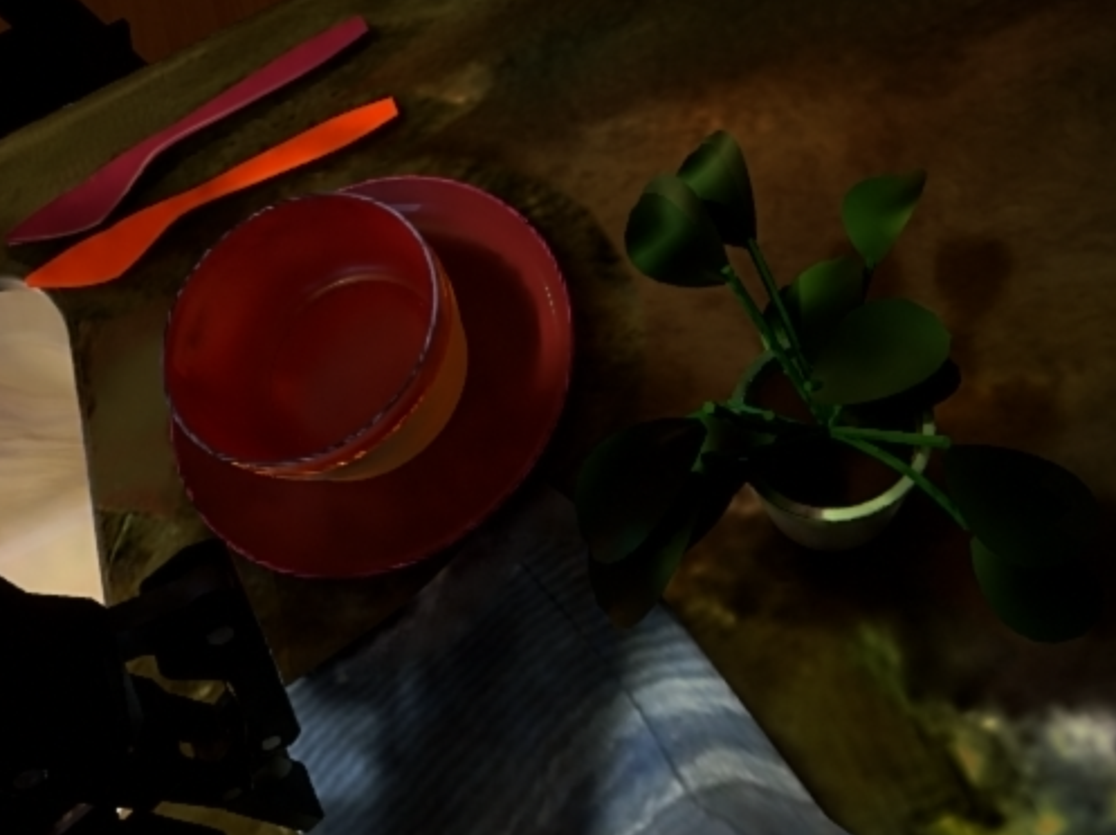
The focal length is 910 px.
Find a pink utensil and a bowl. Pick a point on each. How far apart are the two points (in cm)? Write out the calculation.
Pink utensil: pixel (95, 194), depth ≈ 48.7 cm
Bowl: pixel (337, 292), depth ≈ 41.7 cm
Gap in the image plane ≈ 16.4 cm
Depth gap = 48.7 - 41.7 = 7.0 cm
Distance = sqrt(gap in the image plane^2 + depth gap^2) = sqrt(16.4^2 + 7.0^2) = 17.8 cm
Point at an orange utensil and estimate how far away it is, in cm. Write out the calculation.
Position in the image: (104, 259)
Opposite edges: (47, 287), (392, 100)
Size in the image = sqrt((392 - 47)^2 + (287 - 100)^2) = 392 px
True size ≈ 20.2 cm
Distance from the camera = focal length * true size / size in the image = 910 * 20.2 / 392 = 46.9 cm
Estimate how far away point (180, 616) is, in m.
0.209
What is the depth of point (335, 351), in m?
0.404
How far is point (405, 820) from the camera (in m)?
0.340
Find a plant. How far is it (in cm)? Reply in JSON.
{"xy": [793, 429], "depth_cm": 26.7}
